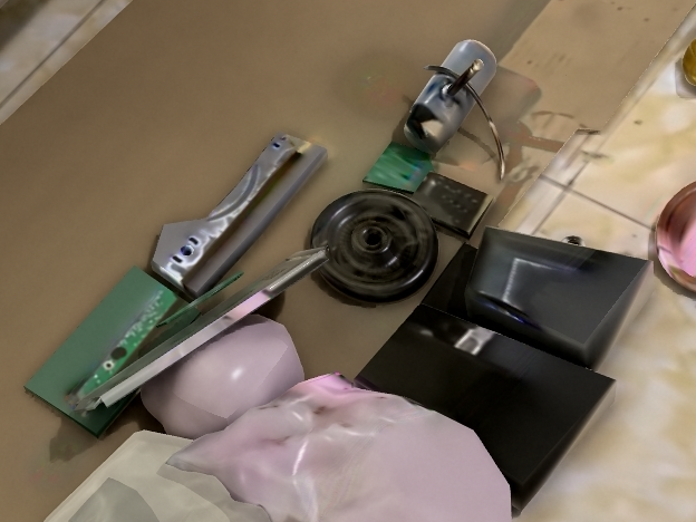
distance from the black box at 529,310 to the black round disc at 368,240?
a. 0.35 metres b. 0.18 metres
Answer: b.
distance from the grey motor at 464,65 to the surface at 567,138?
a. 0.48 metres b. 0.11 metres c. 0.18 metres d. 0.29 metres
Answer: b.
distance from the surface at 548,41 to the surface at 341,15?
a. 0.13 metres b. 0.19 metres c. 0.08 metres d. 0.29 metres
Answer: b.
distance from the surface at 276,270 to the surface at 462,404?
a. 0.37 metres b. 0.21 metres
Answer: b.
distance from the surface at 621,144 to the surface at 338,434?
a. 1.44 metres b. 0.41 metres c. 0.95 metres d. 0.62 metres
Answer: b.
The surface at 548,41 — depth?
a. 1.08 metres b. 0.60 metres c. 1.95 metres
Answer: c.
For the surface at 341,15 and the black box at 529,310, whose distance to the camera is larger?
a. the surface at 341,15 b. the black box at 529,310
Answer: a.
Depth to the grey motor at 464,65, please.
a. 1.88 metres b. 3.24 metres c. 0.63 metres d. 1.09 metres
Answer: a.
